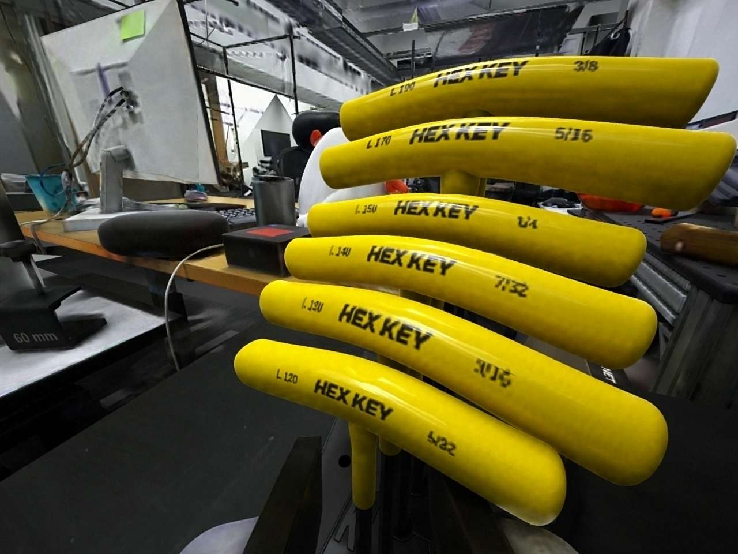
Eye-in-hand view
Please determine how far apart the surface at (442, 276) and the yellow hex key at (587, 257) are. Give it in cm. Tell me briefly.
Around 3.7 centimeters, point to point.
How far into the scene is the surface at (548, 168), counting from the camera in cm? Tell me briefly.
Roughly 8.6 centimeters.
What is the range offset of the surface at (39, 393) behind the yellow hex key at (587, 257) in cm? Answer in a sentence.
That's about 31.1 centimeters.
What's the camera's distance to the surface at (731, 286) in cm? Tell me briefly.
About 25.0 centimeters from the camera.
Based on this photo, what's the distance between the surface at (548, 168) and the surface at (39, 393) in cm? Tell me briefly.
59.4 centimeters
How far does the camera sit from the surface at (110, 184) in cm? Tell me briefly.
Looks like 81.3 centimeters.
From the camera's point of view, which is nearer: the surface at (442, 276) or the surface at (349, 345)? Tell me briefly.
The surface at (442, 276), I think.
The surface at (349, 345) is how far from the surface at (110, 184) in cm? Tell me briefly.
roughly 90.7 centimeters
